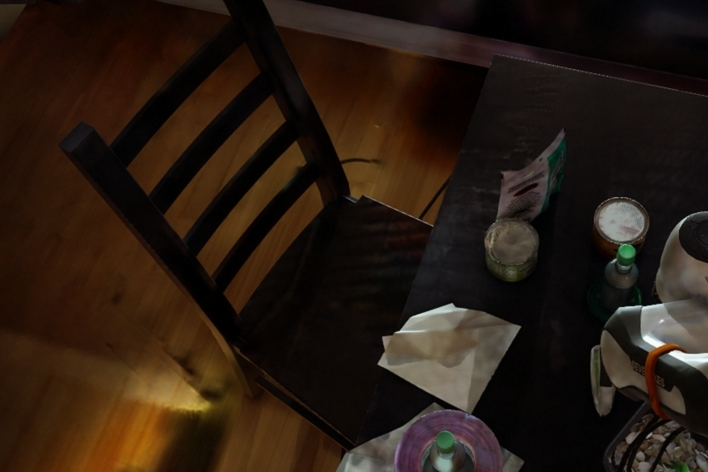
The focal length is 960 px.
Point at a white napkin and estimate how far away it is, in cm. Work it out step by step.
Location: (456, 359)
Edge pixels: (406, 321), (495, 371)
Apparent size = sqrt((495 - 406)**2 + (371 - 321)**2) = 102 px
Physical size ~ 15.8 cm
Depth = focal length * physical size / apparent size = 960 * 15.8 / 102 = 148.7 cm
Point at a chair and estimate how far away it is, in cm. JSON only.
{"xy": [291, 332], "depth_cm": 184.6}
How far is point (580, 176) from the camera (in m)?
1.64
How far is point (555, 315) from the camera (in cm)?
151.5
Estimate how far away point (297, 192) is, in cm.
187.5
